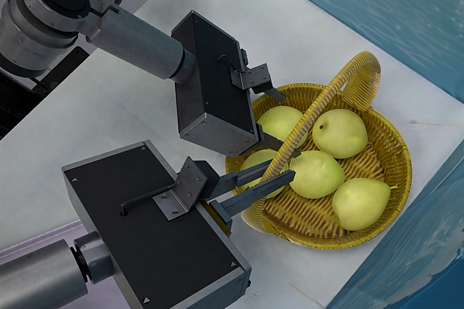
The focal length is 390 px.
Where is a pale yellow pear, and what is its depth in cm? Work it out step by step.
Position in the image: (342, 132)
Endpoints: (316, 145), (363, 122)
Span in the image = sqrt((363 - 316)**2 + (145 - 122)**2) = 52 px
Physical span ~ 7.9 cm
Distance from the camera = focal length * physical span / span in the image = 390 * 7.9 / 52 = 59.2 cm
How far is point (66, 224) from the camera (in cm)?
63.0
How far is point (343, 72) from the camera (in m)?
0.383
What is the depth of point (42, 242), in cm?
63.9
